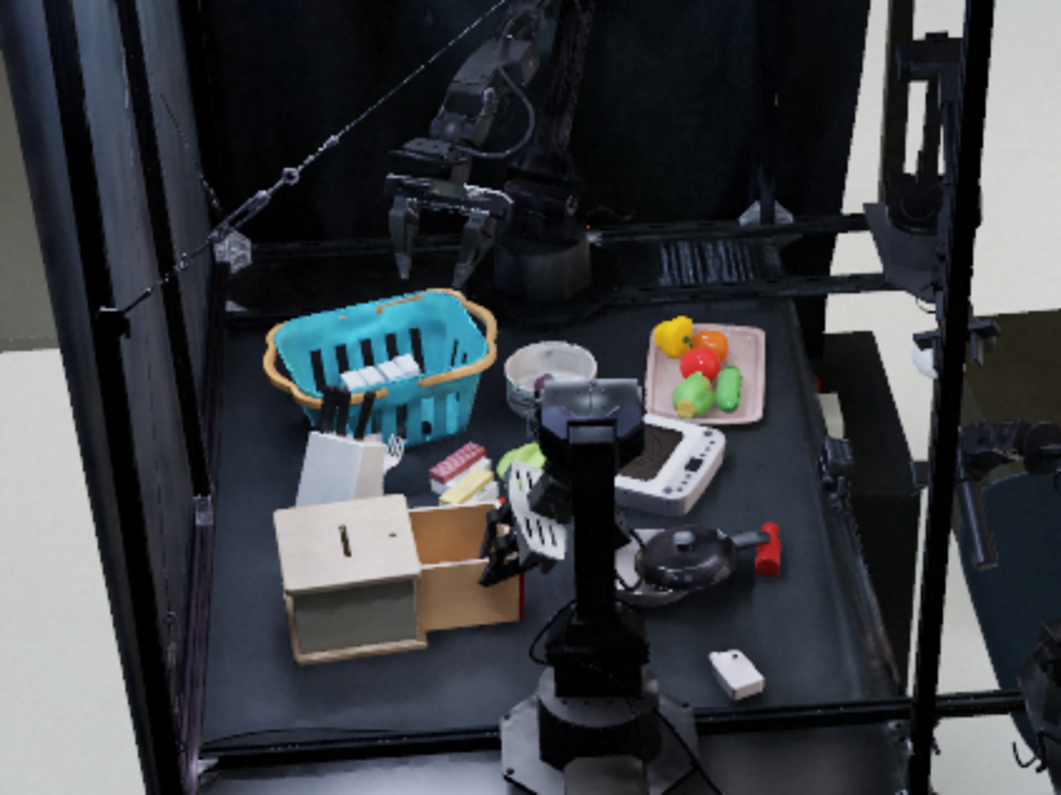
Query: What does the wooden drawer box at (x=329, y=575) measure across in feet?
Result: ~0.5 ft
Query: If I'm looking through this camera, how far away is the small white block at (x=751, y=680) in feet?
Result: ~8.8 ft
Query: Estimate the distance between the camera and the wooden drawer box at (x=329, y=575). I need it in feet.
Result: ~8.8 ft
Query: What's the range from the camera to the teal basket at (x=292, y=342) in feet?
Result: ~10.0 ft
